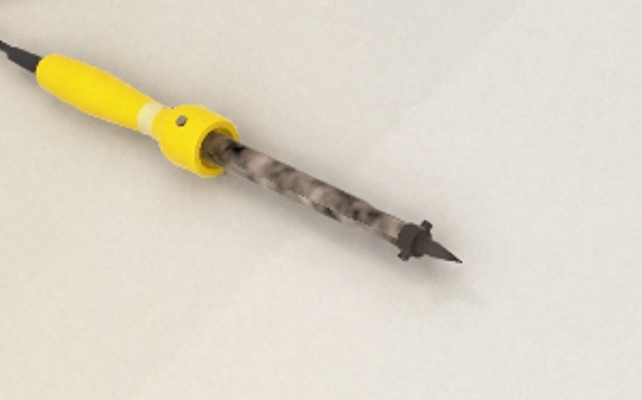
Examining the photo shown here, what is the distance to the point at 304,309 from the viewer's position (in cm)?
53.0

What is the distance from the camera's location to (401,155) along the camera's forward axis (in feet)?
1.800

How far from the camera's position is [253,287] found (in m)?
0.544

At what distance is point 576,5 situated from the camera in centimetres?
55.2

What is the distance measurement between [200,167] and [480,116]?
102mm

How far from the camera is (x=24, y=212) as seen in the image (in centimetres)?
61.3

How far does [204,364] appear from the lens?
535 millimetres

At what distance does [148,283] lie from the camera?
566 mm

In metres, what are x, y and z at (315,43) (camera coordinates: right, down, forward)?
(-0.002, -0.058, 0.596)

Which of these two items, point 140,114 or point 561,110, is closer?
point 561,110

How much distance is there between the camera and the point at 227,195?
0.573m

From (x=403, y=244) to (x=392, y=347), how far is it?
0.107 ft

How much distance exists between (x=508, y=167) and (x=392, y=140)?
47 millimetres

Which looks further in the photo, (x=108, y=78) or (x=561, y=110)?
(x=108, y=78)

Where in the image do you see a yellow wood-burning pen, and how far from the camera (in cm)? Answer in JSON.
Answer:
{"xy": [185, 142], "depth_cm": 56.7}

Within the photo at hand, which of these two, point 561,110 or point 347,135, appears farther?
point 347,135

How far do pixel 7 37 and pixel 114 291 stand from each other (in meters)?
0.159

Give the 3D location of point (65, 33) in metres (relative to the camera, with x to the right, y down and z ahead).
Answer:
(-0.106, -0.069, 0.662)
